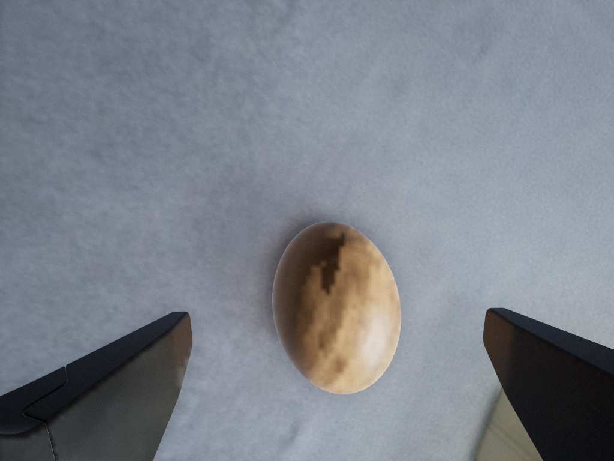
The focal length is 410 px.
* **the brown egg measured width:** 4.1 cm
